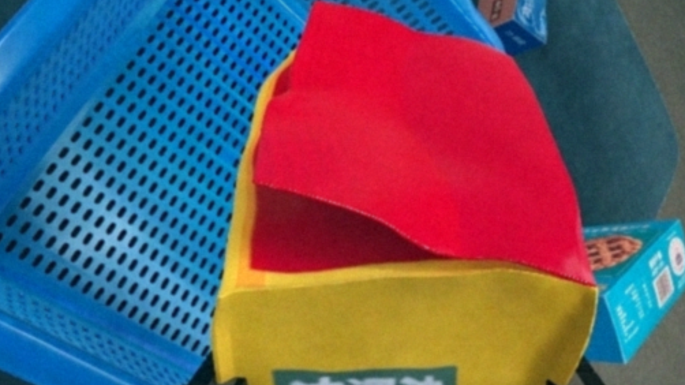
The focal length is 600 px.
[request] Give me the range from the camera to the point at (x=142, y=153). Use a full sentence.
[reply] Measured from the camera, the point at (x=142, y=153) is 384 millimeters away.
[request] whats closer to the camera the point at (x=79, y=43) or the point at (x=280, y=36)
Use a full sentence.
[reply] Out of the point at (x=79, y=43) and the point at (x=280, y=36), closest to the camera is the point at (x=79, y=43).
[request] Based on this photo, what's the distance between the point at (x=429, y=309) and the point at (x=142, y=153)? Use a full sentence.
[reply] The vector from the point at (x=429, y=309) to the point at (x=142, y=153) has a length of 316 millimeters.
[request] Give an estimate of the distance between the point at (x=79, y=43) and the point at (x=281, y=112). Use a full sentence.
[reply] The vector from the point at (x=79, y=43) to the point at (x=281, y=112) has a length of 236 millimeters.
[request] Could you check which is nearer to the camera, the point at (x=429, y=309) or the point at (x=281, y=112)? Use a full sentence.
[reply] When the point at (x=429, y=309) and the point at (x=281, y=112) are compared by distance to the camera, the closer is the point at (x=429, y=309).
